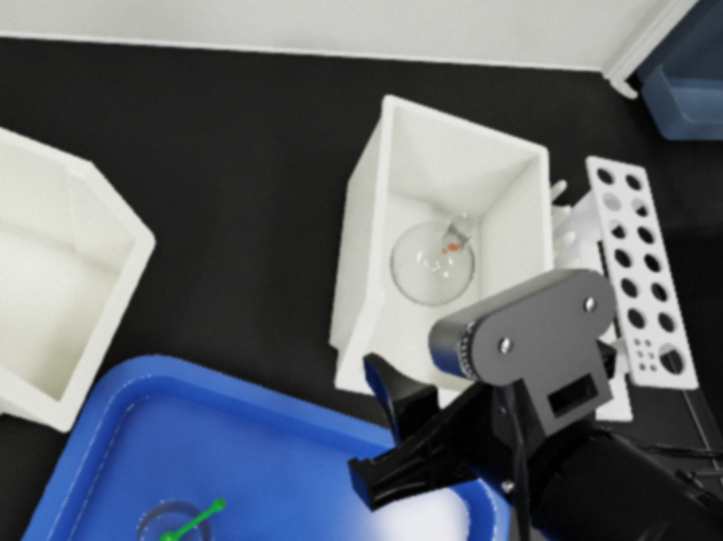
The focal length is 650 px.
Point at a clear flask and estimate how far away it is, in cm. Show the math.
Location: (453, 276)
Edges: (402, 235), (462, 294)
Size in the image = √((462 - 402)² + (294 - 235)²) = 84 px
Physical size ≈ 7.4 cm
Depth = focal length × physical size / size in the image = 650 × 7.4 / 84 = 57.3 cm
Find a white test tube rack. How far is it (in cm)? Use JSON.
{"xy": [593, 213], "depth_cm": 66.9}
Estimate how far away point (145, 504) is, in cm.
46.2
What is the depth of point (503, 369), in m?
0.26
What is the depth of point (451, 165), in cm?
60.6
